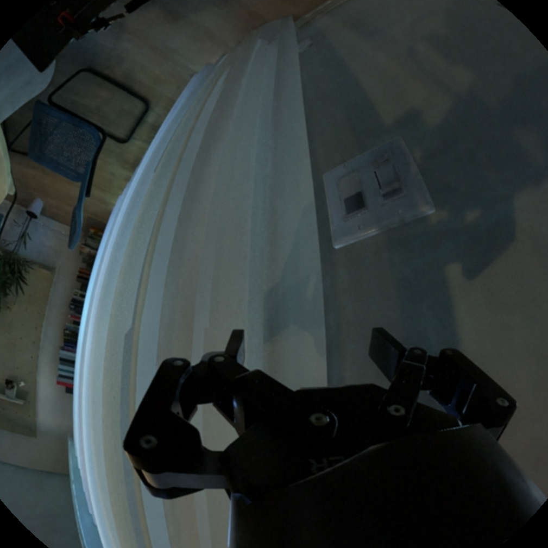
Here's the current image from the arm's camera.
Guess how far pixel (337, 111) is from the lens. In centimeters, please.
33.5
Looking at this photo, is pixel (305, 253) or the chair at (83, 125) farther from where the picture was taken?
chair at (83, 125)
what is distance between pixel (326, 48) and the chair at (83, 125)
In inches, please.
41.0
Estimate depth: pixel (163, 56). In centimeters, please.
82.2
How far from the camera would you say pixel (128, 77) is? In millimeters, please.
887
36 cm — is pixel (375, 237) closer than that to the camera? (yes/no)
Yes
